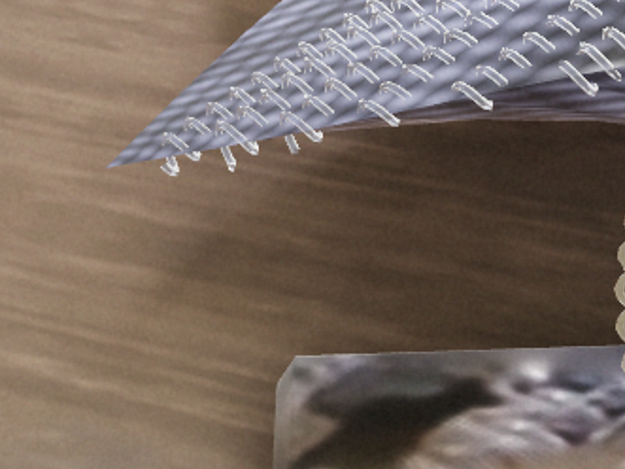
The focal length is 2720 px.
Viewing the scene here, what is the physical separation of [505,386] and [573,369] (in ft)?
0.049

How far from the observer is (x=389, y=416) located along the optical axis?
22.19 inches

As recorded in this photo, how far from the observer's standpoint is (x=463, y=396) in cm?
56.6

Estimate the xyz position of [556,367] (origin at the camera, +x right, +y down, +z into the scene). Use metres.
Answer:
(0.051, 0.028, 0.569)

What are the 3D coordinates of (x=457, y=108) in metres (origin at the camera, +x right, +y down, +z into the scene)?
(0.030, -0.026, 0.569)

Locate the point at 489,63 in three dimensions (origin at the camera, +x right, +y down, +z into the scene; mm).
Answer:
(37, -36, 566)

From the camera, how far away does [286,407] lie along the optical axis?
0.570 m

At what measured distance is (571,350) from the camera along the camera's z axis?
0.573 metres

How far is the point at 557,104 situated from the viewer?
1.856 ft

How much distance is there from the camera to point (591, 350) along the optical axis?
57.2 cm

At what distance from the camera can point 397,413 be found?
564 millimetres

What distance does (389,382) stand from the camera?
1.870ft

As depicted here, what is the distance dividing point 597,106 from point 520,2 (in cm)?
2.9

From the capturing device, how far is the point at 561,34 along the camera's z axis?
22.09 inches
